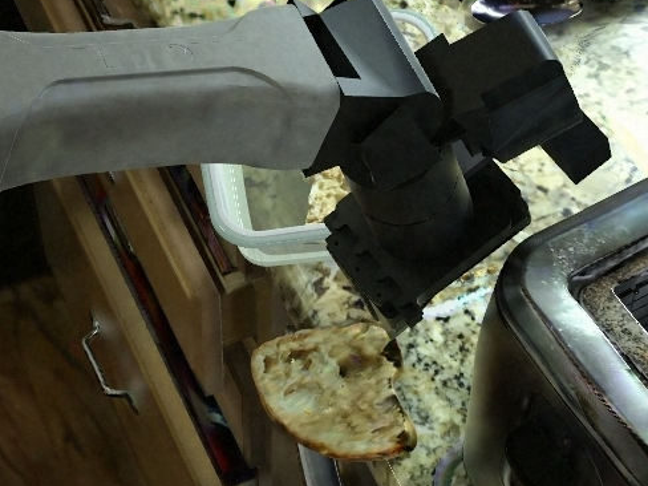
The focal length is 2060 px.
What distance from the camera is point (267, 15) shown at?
961mm

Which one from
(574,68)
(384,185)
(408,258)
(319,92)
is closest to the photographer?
(319,92)

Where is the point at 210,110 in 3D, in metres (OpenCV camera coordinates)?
(-0.051, -0.059, 0.926)

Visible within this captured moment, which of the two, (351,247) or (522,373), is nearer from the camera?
(522,373)

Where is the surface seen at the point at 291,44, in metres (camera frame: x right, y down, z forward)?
(-0.015, -0.092, 0.953)

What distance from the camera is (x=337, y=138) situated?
3.180ft

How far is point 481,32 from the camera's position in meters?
1.030

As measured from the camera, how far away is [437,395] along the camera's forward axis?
122.5cm

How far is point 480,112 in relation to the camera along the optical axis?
101.3 centimetres

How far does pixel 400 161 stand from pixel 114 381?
42.64 inches

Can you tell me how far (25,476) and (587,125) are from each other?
1.244 meters

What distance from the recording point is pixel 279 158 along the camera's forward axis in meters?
0.963

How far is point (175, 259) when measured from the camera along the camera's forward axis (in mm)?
1523

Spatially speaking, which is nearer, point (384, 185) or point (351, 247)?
point (384, 185)

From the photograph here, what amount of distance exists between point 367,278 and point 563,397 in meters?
0.165

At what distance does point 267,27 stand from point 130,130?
0.290 feet

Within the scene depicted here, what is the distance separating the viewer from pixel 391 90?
3.156ft

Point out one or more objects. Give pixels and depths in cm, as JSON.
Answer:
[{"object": "bread slice", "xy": [357, 360], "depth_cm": 122.6}]
